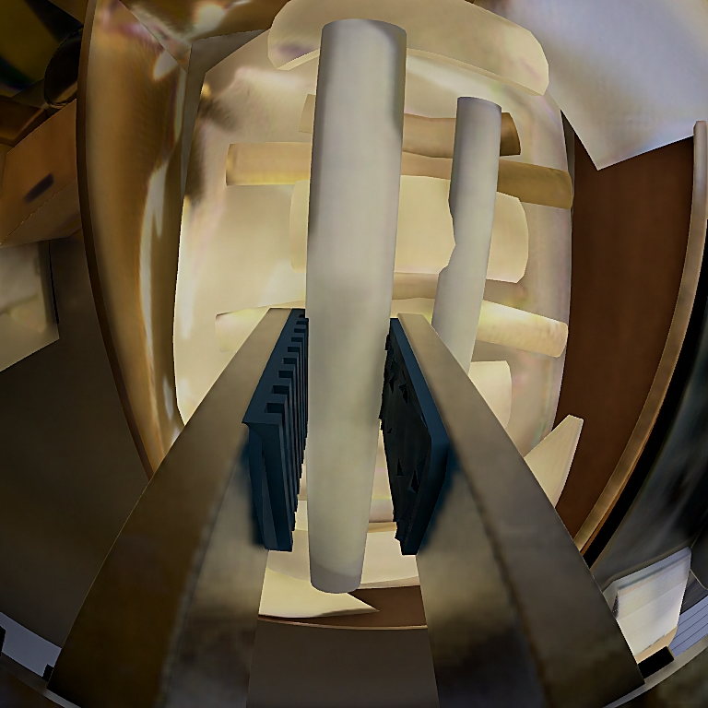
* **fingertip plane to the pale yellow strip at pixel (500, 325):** 0.04m.
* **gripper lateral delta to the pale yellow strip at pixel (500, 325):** Right 0.06m.
